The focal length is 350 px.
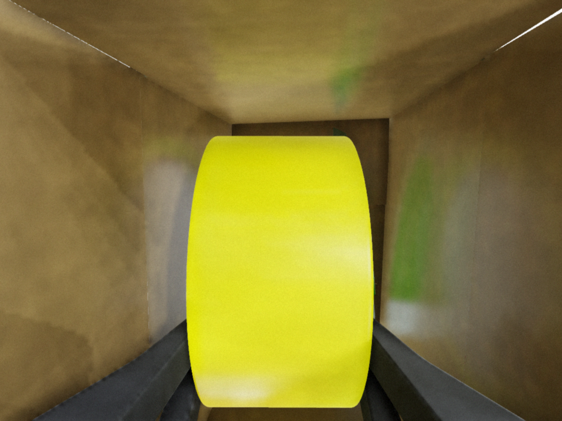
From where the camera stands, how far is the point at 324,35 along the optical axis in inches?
2.55

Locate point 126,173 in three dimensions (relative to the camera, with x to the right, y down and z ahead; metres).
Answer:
(-0.037, -0.009, 0.084)

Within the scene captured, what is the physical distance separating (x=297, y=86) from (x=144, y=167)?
0.165 feet

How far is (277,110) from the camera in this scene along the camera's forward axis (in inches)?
5.81

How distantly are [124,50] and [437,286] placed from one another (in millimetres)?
106

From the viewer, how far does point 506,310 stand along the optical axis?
0.237ft

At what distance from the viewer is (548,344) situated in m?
0.060

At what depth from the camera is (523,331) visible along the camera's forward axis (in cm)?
6.7

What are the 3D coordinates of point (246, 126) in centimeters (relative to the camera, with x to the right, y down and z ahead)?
(-1.9, -4.5, 18.8)

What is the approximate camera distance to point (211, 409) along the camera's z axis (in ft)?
0.530

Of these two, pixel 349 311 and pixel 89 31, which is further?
pixel 349 311

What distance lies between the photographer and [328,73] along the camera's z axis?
0.092 meters

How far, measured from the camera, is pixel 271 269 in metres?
0.085

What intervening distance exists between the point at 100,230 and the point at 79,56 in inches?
1.39

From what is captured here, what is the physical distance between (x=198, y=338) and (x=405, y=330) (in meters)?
0.094

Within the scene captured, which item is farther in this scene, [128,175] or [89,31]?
[128,175]

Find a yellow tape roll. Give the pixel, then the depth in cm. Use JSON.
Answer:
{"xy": [302, 281], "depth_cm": 8.5}
